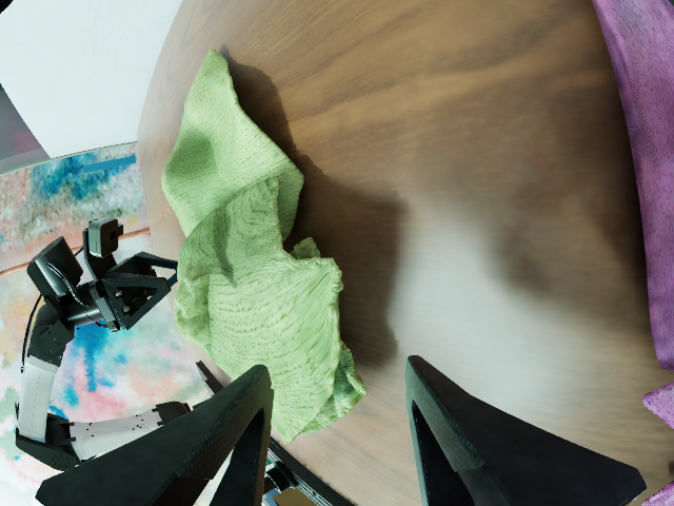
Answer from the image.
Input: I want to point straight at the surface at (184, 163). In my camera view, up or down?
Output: up
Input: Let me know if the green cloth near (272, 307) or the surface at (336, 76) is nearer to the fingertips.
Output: green cloth near (272, 307)
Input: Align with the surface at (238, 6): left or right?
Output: left
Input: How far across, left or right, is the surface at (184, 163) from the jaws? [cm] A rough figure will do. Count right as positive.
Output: -13
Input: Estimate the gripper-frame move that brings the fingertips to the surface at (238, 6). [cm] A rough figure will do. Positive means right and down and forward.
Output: (-9, -21, 18)
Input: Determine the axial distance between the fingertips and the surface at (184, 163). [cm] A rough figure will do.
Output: 15
